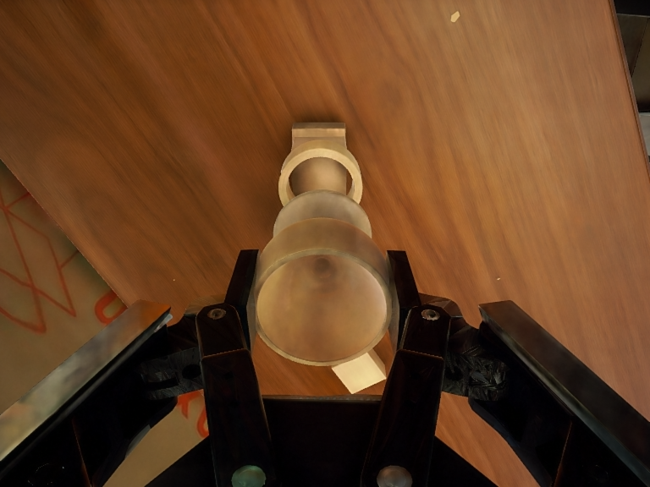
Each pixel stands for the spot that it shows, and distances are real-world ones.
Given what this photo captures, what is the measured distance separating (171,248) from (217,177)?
0.197ft

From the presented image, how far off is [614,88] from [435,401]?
9.83 inches

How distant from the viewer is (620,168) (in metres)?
0.295

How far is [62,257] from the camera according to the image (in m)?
0.324

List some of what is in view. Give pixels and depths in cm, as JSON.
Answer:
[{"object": "wooden goblet", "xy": [300, 287], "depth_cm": 18.5}, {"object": "light wooden ring", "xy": [316, 146], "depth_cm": 23.0}]

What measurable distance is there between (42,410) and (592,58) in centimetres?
29.3

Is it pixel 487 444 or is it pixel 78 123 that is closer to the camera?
pixel 78 123

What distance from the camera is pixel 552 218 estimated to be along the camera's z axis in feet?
1.018

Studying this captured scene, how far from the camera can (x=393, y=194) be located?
0.302 metres

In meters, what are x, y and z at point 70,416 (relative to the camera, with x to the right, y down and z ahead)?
(-0.054, 0.037, 0.104)

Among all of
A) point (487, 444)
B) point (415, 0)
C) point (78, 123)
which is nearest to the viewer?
point (415, 0)

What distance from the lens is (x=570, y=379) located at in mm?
108

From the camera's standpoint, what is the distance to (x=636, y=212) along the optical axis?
308 mm

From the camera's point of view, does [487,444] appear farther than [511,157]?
Yes

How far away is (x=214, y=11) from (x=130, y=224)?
0.454 feet

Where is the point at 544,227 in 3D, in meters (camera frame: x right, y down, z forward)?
(0.139, -0.010, 0.313)

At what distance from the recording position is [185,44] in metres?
0.262

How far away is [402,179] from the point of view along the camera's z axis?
0.298m
